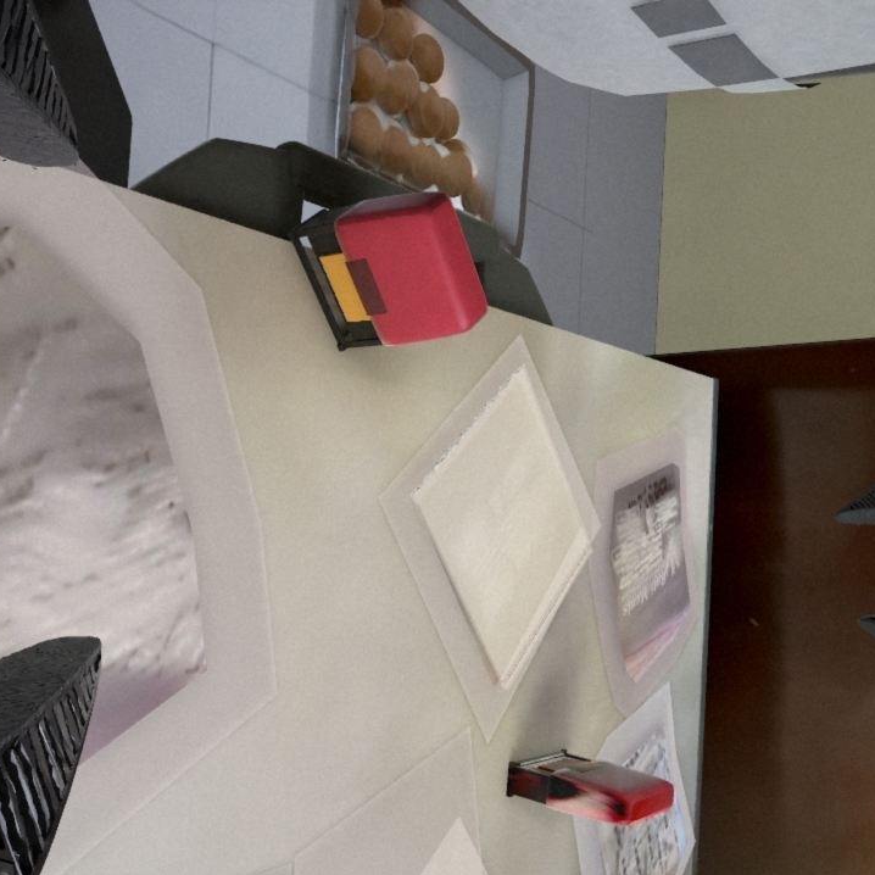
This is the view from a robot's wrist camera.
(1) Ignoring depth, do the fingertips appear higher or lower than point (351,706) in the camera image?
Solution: In the camera image, the fingertips appear higher than point (351,706).
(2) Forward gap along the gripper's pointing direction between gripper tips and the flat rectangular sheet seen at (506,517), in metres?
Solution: Roughly 0.420 m.
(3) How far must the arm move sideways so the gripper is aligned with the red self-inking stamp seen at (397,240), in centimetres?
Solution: Roughly 3.1 cm right.
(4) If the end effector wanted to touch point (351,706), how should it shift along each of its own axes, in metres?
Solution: The hand-frame displacement from the fingertips to point (351,706) is 0.005 m left, 0.171 m down and 0.305 m forward.
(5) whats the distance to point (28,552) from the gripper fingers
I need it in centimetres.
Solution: That's about 18.4 cm.
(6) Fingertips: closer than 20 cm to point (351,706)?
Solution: no
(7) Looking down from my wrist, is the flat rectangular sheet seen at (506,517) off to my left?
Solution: no
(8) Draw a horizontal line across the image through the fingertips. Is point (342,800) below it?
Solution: Yes.
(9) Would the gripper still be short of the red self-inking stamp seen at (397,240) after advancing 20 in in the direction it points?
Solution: no
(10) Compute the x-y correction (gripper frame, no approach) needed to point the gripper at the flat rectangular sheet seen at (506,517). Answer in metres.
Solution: It's 0.080 m right and 0.076 m down in the gripper's frame.
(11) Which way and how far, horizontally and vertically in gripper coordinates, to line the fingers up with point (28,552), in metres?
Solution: To line the gripper up with point (28,552) in its own frame, it should move 0.102 m left and 0.058 m down.
